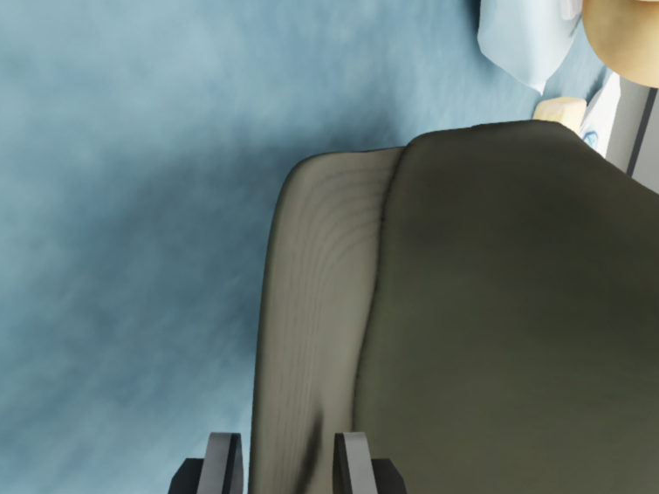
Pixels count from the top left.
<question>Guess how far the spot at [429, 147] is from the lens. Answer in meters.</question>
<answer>~0.17 m</answer>
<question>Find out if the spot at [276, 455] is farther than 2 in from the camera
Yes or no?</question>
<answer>yes</answer>
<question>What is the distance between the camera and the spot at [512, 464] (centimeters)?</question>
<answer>~14 cm</answer>
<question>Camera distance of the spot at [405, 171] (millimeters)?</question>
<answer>~165 mm</answer>
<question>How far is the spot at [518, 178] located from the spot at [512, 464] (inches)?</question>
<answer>~4 in</answer>
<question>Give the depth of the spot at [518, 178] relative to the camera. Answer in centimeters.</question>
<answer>~16 cm</answer>
